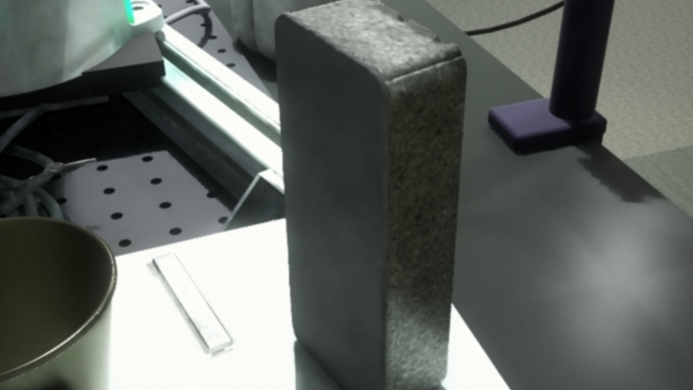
When the grey cable coil at pixel [11, 196] and pixel [209, 321] are compared by camera distance, the farther is the grey cable coil at pixel [11, 196].
From where the picture was taken, the grey rectangular block at pixel [354, 100] is about 233 mm away.
Looking at pixel [269, 357] and pixel [519, 201], the camera sits closer to pixel [269, 357].
Going straight from the grey cable coil at pixel [11, 196] to the grey rectangular block at pixel [354, 100] covers 275 mm.
Ranking pixel [356, 225] and pixel [560, 103] by depth, the farther comes out as pixel [560, 103].
